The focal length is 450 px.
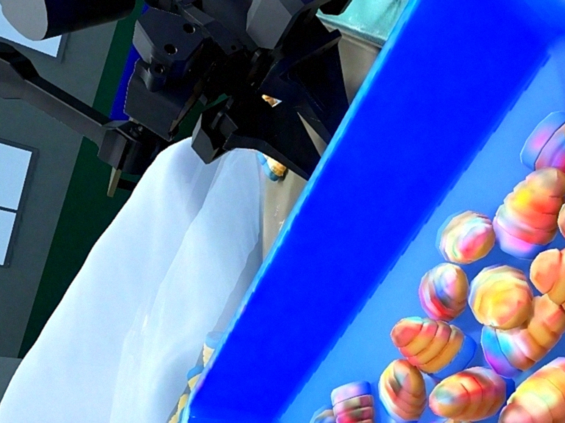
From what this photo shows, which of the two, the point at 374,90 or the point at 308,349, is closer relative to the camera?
the point at 374,90

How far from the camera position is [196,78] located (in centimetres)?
26.1

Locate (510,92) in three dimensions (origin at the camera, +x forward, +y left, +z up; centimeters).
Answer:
(21.4, -11.1, 5.8)

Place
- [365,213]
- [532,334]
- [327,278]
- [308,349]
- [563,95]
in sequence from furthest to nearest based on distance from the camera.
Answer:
[308,349] → [327,278] → [365,213] → [563,95] → [532,334]

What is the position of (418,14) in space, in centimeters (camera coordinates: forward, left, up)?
(19.4, -5.9, 8.6)

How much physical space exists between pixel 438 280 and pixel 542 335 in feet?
0.161

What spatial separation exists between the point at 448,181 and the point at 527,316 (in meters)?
0.097

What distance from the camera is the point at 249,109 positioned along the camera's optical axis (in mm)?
331

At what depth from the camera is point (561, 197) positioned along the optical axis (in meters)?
0.163

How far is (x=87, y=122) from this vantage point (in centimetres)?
79.9

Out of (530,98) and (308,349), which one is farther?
(308,349)

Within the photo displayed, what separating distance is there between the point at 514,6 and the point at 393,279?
152 mm

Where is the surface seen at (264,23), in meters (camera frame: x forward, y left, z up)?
(0.233, 0.009, 0.096)

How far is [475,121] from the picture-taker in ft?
0.726

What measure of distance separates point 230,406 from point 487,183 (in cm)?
23.6

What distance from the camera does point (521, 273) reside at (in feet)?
0.573

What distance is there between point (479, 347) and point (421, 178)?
0.089m

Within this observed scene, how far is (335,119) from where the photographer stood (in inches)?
11.09

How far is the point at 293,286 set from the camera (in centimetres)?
27.3

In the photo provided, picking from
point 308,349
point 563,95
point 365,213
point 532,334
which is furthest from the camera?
point 308,349

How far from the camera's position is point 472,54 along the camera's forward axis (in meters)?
0.204

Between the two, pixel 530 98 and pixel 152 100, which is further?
pixel 152 100

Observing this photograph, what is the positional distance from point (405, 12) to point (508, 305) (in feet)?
0.432
